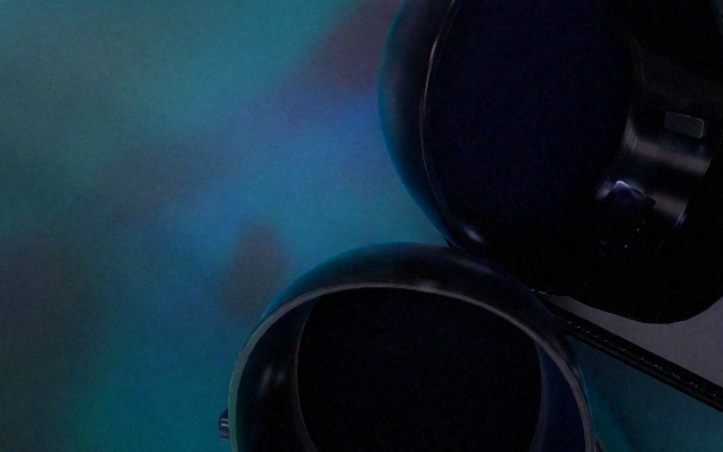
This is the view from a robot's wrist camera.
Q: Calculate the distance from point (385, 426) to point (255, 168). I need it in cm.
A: 10.5 cm.
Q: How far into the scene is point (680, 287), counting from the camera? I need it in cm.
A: 17.1 cm.
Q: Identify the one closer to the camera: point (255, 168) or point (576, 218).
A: Point (576, 218).
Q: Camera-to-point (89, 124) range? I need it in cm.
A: 27.0 cm.
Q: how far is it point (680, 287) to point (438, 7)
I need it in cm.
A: 9.3 cm.
